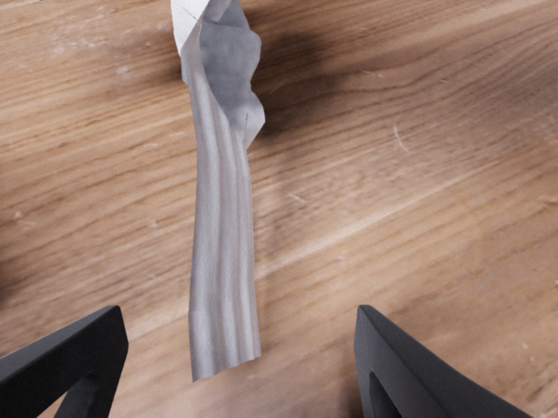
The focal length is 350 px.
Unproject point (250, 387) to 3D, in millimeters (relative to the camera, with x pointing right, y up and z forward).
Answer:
(-10, -62, 122)

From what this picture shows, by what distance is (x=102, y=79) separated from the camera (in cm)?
21.6

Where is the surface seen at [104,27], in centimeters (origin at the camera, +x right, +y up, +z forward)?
(-12.4, 12.9, 24.9)

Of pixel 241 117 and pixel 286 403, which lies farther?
pixel 241 117

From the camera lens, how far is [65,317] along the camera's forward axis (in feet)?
0.441

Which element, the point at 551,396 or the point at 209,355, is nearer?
the point at 209,355

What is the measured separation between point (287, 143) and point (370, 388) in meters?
0.137

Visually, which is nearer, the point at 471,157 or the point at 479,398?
the point at 479,398

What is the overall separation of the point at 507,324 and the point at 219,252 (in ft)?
0.385

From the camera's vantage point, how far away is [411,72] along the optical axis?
0.226m

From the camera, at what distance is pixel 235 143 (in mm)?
132

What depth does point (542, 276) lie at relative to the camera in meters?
0.147

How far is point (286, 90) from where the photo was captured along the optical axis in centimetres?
21.4

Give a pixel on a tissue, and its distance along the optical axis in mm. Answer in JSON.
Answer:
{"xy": [228, 51], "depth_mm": 166}

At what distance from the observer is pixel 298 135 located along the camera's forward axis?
19.2cm

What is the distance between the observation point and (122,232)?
0.511 ft

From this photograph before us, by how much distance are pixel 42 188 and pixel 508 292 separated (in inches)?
8.43

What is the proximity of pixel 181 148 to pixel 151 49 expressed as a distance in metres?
0.096
